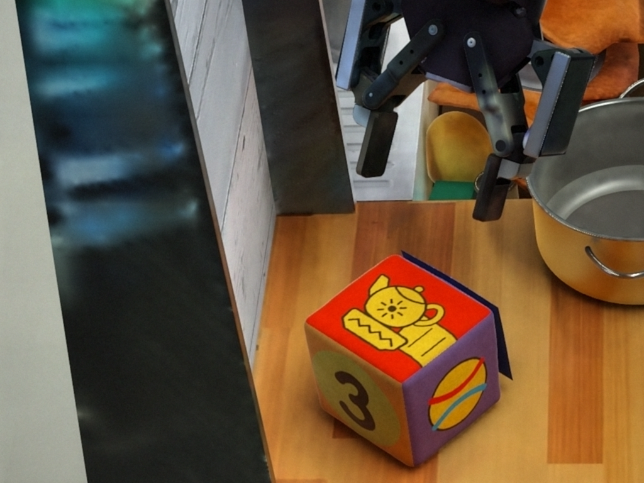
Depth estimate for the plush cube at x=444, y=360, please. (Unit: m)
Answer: 1.33 m.
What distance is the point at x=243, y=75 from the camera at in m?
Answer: 1.43 m.
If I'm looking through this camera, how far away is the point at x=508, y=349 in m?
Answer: 1.43 m.
